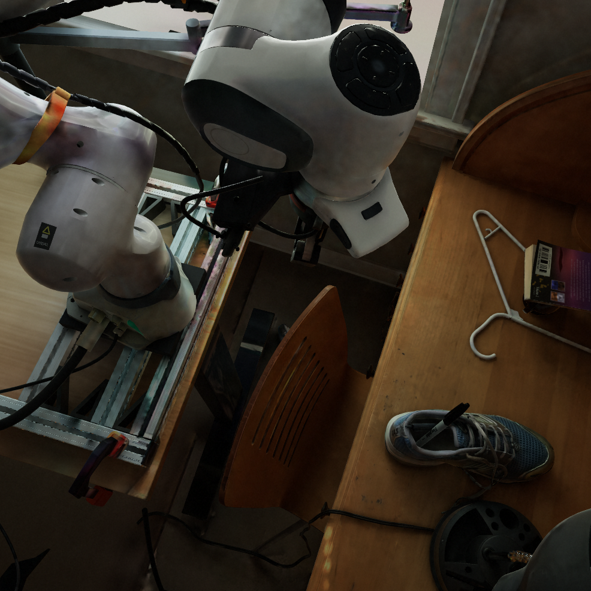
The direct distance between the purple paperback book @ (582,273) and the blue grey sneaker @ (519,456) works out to 326 mm.
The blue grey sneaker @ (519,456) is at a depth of 863 mm.
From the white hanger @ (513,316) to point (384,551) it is 469 mm.
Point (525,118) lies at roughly 982 mm from the camera.
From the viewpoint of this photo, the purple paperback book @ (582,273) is 927 mm away.
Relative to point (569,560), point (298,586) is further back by 1099 mm.
